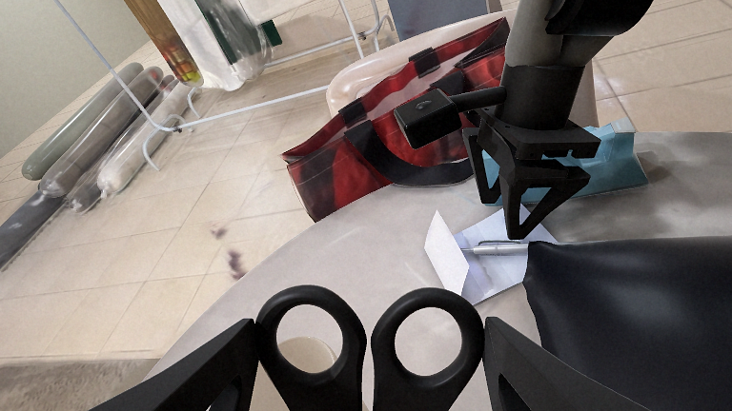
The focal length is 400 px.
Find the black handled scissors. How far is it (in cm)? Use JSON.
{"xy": [338, 381], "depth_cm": 11.2}
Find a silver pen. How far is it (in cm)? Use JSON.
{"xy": [499, 249], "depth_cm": 39.4}
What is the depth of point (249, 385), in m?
0.105
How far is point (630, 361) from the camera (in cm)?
24.9
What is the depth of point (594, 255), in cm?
32.1
